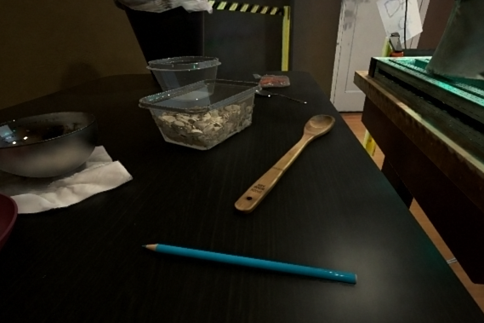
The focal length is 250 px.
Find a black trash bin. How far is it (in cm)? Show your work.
Position in the image: (165, 3)
Endpoints: (129, 21), (211, 7)
Size in the image = sqrt((211 - 129)^2 + (21 - 7)^2) = 83 px
Actual size ≈ 25.1 cm
Depth = focal length * actual size / size in the image = 250 * 25.1 / 83 = 75.6 cm
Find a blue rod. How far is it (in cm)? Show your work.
Position in the image: (276, 266)
Endpoints: (143, 246), (357, 279)
Size in the image = sqrt((357 - 143)^2 + (279 - 246)^2) = 217 px
Actual size ≈ 17.3 cm
Depth = focal length * actual size / size in the image = 250 * 17.3 / 217 = 19.9 cm
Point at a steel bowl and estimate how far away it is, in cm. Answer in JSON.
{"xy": [64, 147], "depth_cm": 28.1}
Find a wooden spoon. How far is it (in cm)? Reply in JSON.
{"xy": [272, 176], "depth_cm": 29.7}
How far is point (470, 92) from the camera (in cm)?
28.7
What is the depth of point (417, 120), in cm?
31.9
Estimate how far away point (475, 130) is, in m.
0.247
